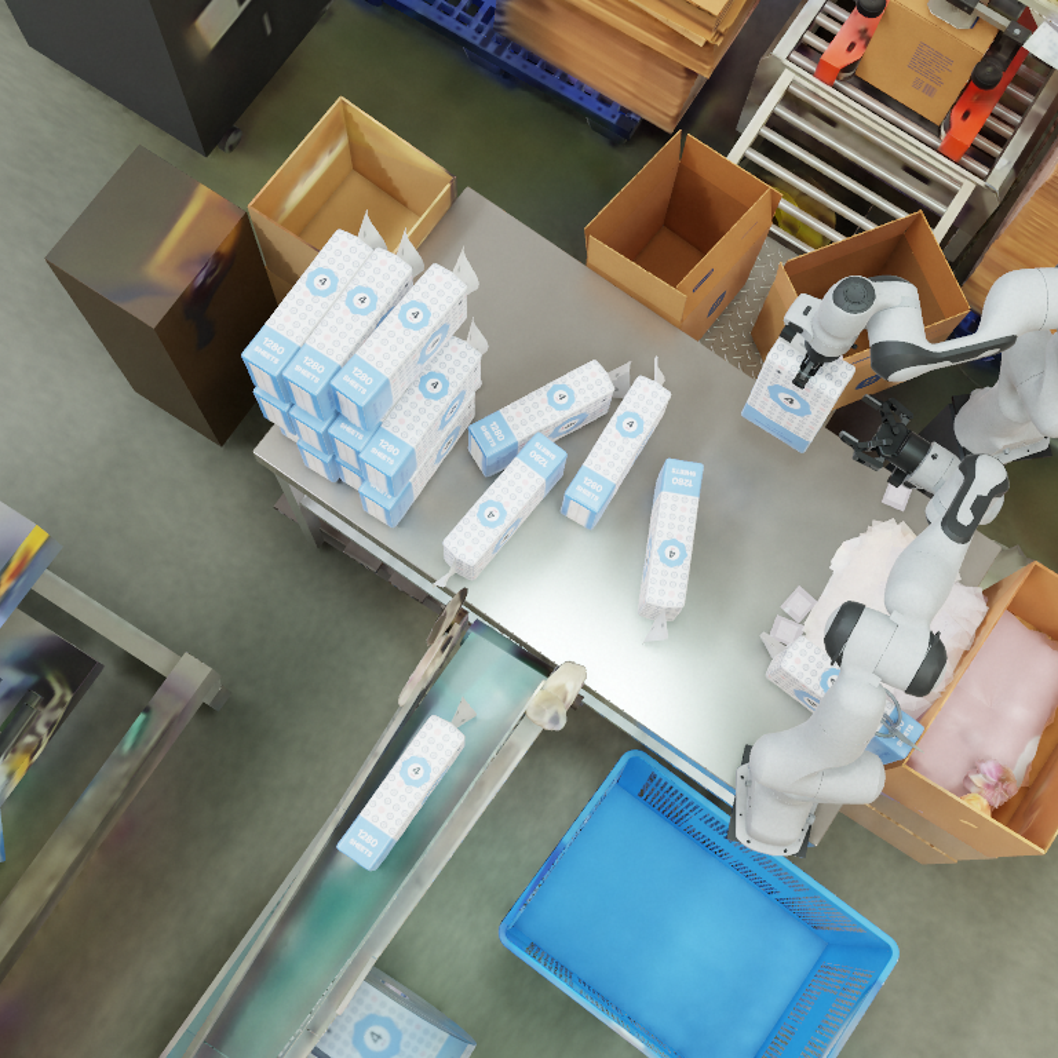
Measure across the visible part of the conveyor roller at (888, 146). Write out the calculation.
Real size ≈ 52.6 cm
Edge pixels: (789, 85), (958, 189)
Apparent size = √((958 − 789)² + (189 − 85)²) = 198 px
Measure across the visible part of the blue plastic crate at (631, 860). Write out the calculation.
Real size ≈ 88.3 cm
Edge pixels: (560, 840), (841, 1051)
Apparent size = √((841 − 560)² + (1051 − 840)²) = 351 px
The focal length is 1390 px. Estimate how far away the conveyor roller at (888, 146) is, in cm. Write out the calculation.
Depth = focal length × real size ÷ apparent size = 1390 × 52.6 ÷ 198 = 369.3 cm
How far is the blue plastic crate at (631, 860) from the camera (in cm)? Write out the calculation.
Depth = focal length × real size ÷ apparent size = 1390 × 88.3 ÷ 351 = 349.7 cm
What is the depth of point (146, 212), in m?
3.071
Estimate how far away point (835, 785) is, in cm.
258.0
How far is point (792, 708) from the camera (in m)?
2.999
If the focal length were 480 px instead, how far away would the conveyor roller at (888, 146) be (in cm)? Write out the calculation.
Depth = focal length × real size ÷ apparent size = 480 × 52.6 ÷ 198 = 127.5 cm
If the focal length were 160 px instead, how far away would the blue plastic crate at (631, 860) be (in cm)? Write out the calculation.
Depth = focal length × real size ÷ apparent size = 160 × 88.3 ÷ 351 = 40.3 cm
